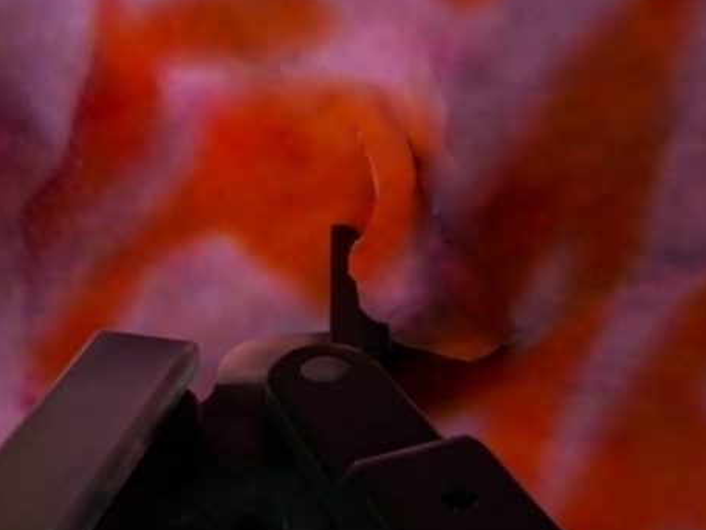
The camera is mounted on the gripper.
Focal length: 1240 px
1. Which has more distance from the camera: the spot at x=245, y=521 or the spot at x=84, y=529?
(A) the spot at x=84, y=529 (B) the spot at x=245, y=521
(B)
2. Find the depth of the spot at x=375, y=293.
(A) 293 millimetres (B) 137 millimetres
(B)
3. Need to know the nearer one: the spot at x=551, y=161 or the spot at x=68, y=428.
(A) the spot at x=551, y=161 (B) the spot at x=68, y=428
(B)
